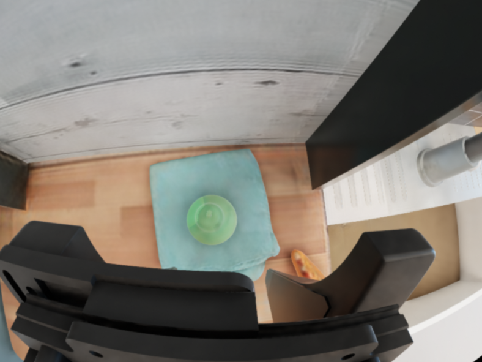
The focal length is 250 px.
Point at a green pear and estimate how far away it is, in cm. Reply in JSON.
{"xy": [203, 218], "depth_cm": 16.9}
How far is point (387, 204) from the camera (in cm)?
23.8
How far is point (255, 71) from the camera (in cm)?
12.9
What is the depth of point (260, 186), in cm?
22.7
